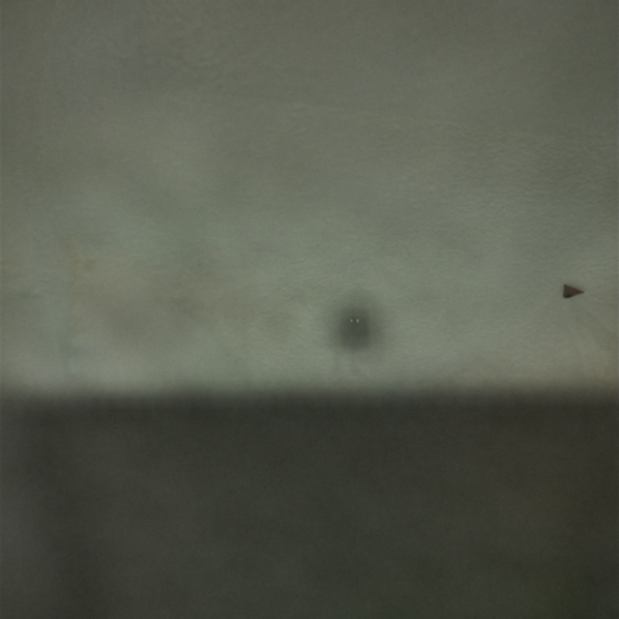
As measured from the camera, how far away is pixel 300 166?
2.477m

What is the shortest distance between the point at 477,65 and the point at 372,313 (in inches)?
22.94

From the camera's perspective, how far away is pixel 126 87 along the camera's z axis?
2.430m

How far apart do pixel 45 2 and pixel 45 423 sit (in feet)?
3.247

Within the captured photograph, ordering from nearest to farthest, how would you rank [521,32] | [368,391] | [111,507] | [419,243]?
[521,32] → [419,243] → [368,391] → [111,507]

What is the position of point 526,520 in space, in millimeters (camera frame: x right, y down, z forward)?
(502, 489, 2865)

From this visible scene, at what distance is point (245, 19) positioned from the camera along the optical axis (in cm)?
233.8

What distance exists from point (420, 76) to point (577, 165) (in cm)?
35.8

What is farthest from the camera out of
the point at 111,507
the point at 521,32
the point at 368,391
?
the point at 111,507

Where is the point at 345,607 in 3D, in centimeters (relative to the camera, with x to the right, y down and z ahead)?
(8.9, 73.6, 305.4)

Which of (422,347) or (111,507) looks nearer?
(422,347)

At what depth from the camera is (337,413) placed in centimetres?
276.7

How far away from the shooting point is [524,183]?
2448 mm

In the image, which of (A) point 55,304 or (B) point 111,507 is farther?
(B) point 111,507

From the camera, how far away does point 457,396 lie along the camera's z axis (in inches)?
106.79

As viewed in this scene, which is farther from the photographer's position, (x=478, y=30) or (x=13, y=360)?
(x=13, y=360)

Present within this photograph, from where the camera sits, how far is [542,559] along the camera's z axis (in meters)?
2.917

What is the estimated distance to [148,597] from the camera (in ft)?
10.173

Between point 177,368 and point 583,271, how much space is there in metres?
0.905

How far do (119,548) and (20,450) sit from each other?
354mm

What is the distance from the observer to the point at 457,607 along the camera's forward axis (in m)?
3.018

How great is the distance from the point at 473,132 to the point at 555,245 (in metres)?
0.297

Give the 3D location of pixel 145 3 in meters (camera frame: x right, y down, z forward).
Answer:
(-0.310, -0.579, 2.341)
